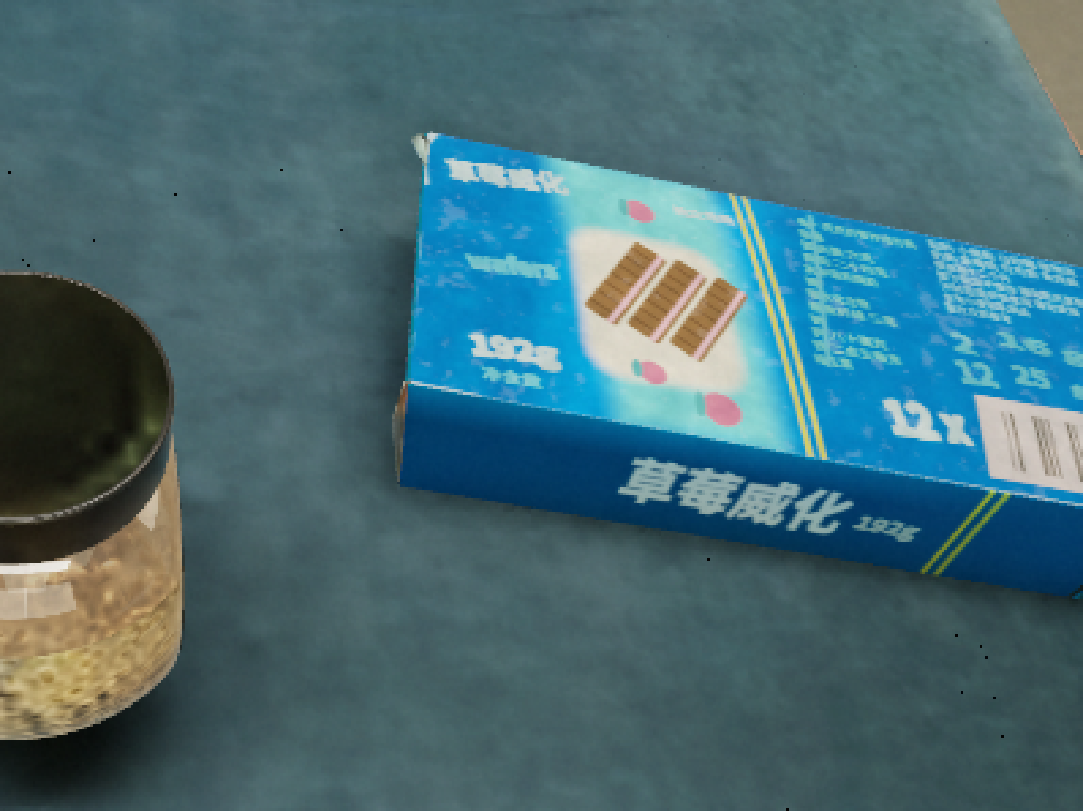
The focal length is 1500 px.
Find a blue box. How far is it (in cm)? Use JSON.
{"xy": [570, 357], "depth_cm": 40.6}
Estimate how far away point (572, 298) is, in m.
0.42
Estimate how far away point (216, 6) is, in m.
0.54
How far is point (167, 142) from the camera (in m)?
0.49
